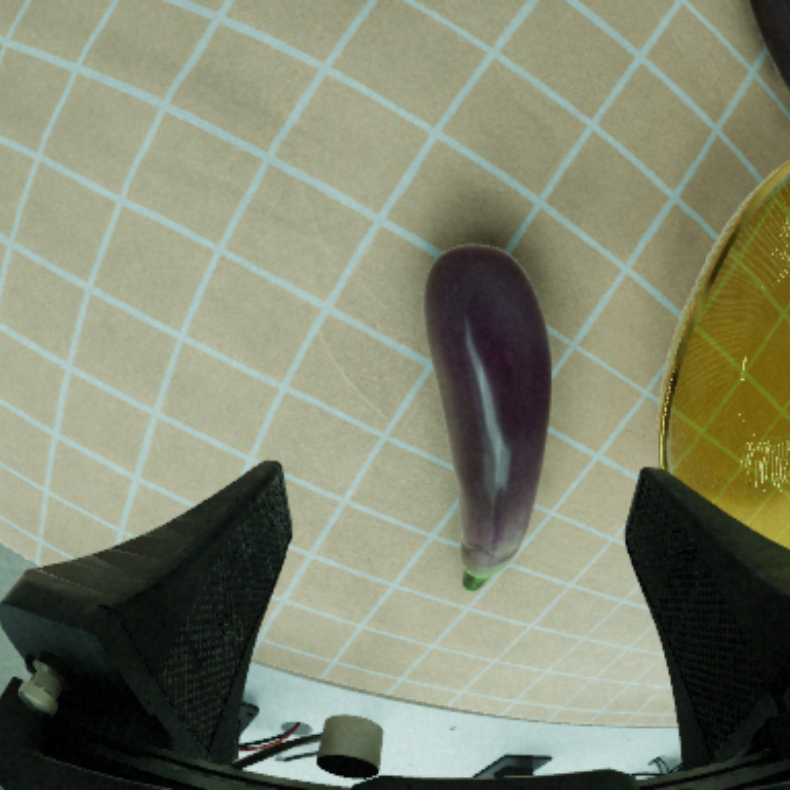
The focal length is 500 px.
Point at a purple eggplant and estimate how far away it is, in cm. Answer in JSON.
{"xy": [507, 426], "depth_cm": 17.1}
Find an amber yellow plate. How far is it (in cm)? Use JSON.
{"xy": [780, 400], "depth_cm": 23.9}
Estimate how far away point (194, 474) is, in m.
0.206
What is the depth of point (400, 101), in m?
0.158
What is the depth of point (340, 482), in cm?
22.0
